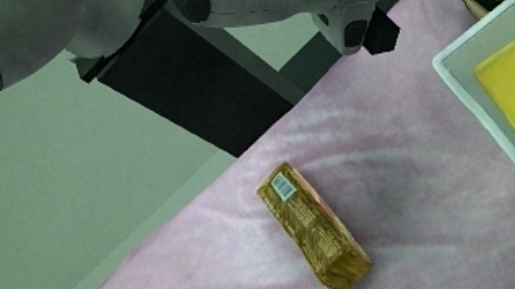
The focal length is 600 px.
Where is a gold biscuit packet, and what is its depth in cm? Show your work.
Pixel: (298, 213)
Opposite edges: (271, 174), (355, 283)
Size in the image = sqrt((355 - 271)^2 + (283 - 174)^2) = 138 px
Physical size: about 16.4 cm
Distance from the camera = focal length * physical size / size in the image = 600 * 16.4 / 138 = 71.3 cm
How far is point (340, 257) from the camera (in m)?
0.644
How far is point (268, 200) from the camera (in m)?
0.730
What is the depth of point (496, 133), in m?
0.395
